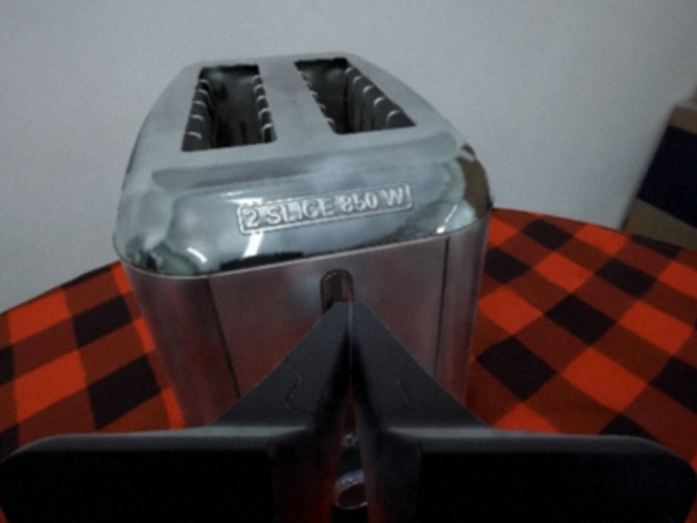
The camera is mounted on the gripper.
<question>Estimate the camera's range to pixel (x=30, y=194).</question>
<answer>Roughly 41.9 cm</answer>
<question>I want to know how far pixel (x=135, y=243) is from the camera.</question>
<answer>Roughly 12.3 cm</answer>
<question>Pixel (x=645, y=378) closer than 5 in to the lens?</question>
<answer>No</answer>
